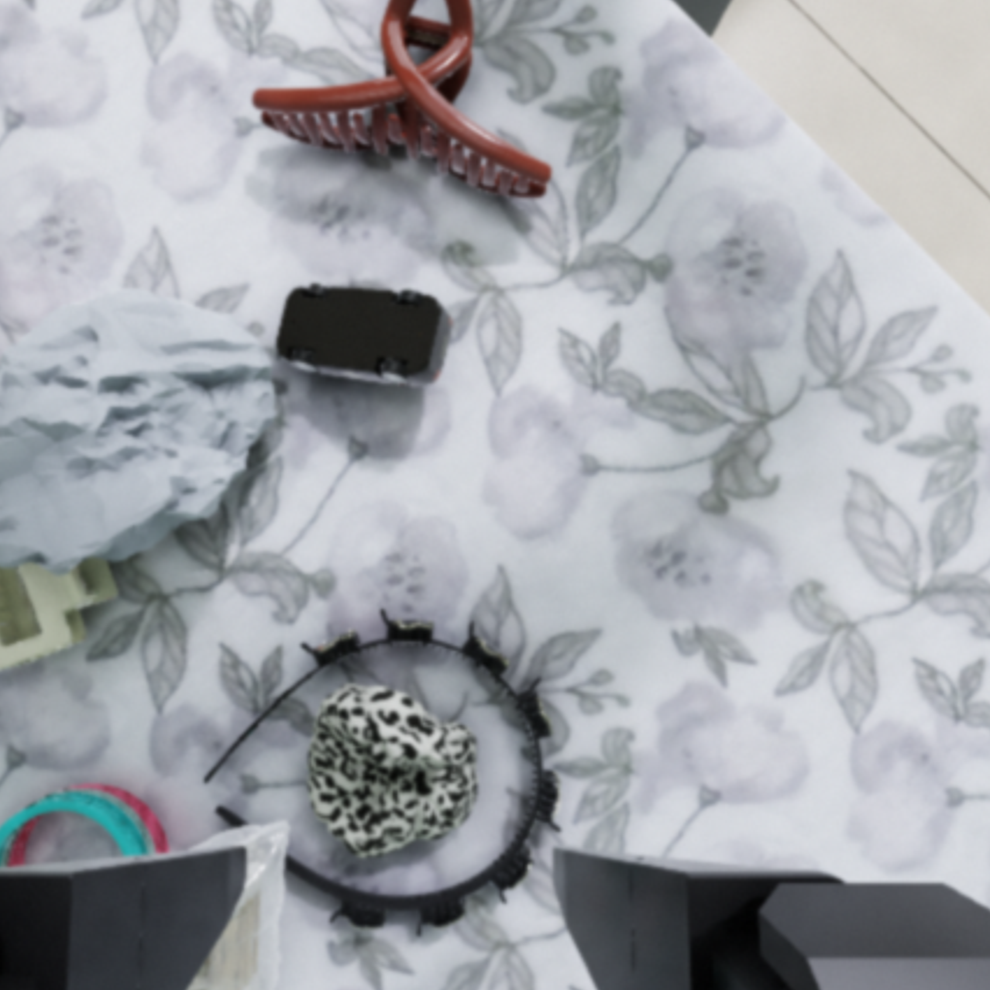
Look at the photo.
The up/down move of the end effector in its own frame that lines it up with the leopard print cloth near x=412, y=768 is 0.7 cm up.
The lateral offset of pixel x=291, y=770 from the gripper fingertips is 5.1 cm left.
The forward offset of the black toy car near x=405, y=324 from the gripper's fingertips along the gripper's pointing direction is 4.4 cm.
The gap from the gripper tips to the black headband near x=370, y=905 is around 9.9 cm.
Relative to where the gripper currently aims, the crumpled paper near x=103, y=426 lies 10.5 cm left and 13.1 cm up.
